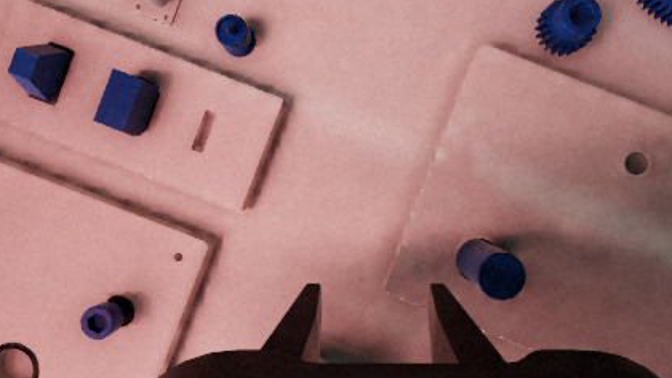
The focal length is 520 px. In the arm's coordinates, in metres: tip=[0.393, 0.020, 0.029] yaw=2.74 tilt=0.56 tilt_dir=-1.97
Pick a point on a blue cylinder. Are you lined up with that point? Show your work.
Blue cylinder: at (508, 277)
Spot straight below the gripper: (371, 262)
Error right in the image ≈ 0.044 m
Error up in the image ≈ 0.002 m
Image right, in the arm's axes = (cos(yaw), sin(yaw)) = (cos(2.74), sin(2.74)) = (-0.920, 0.391)
Image up, in the arm's axes = (-sin(yaw), cos(yaw)) = (-0.391, -0.920)
Move = error right × image right + error up × image up = 0.044 × (-0.920, 0.391) + 0.002 × (-0.391, -0.920) = (-0.041, 0.015) m
Goal = tip + move = (0.393, 0.020) + (-0.041, 0.015) = (0.352, 0.035) m
Length of the move = √((-0.041)² + 0.015²) = 0.044 m
Lined up (within 0.02 m)? 0.044 ≥ 0.02, so no
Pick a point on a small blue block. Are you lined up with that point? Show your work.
Small blue block: at (50, 60)
Spot straight below the gripper: (371, 262)
Error right in the image ≈ -0.124 m
Error up in the image ≈ 0.081 m
Image right, in the arm's axes = (cos(yaw), sin(yaw)) = (cos(2.74), sin(2.74)) = (-0.920, 0.391)
Image up, in the arm's axes = (-sin(yaw), cos(yaw)) = (-0.391, -0.920)
Move = error right × image right + error up × image up = -0.124 × (-0.920, 0.391) + 0.081 × (-0.391, -0.920) = (0.082, -0.123) m
Goal = tip + move = (0.393, 0.020) + (0.082, -0.123) = (0.475, -0.103) m
Length of the move = √(0.082² + (-0.123)²) = 0.148 m
Lined up (within 0.02 m)? 0.148 ≥ 0.02, so no
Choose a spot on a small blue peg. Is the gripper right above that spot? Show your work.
Small blue peg: at (234, 32)
Spot straight below the gripper: (371, 262)
Error right in the image ≈ -0.053 m
Error up in the image ≈ 0.092 m
Image right, in the arm's axes = (cos(yaw), sin(yaw)) = (cos(2.74), sin(2.74)) = (-0.920, 0.391)
Image up, in the arm's axes = (-sin(yaw), cos(yaw)) = (-0.391, -0.920)
Move = error right × image right + error up × image up = -0.053 × (-0.920, 0.391) + 0.092 × (-0.391, -0.920) = (0.013, -0.105) m
Goal = tip + move = (0.393, 0.020) + (0.013, -0.105) = (0.406, -0.085) m
Length of the move = √(0.013² + (-0.105)²) = 0.106 m
Lined up (within 0.02 m)? 0.106 ≥ 0.02, so no
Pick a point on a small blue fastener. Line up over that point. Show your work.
Small blue fastener: at (101, 329)
Spot straight below the gripper: (371, 262)
Error right in the image ≈ -0.103 m
Error up in the image ≈ -0.022 m
Image right, in the arm's axes = (cos(yaw), sin(yaw)) = (cos(2.74), sin(2.74)) = (-0.920, 0.391)
Image up, in the arm's axes = (-sin(yaw), cos(yaw)) = (-0.391, -0.920)
Move = error right × image right + error up × image up = -0.103 × (-0.920, 0.391) + (-0.022) × (-0.391, -0.920) = (0.103, -0.020) m
Goal = tip + move = (0.393, 0.020) + (0.103, -0.020) = (0.496, 0.000) m
Length of the move = √(0.103² + (-0.020)²) = 0.105 m
Lined up before the move (within 0.02 m)? 0.105 ≥ 0.02, so no
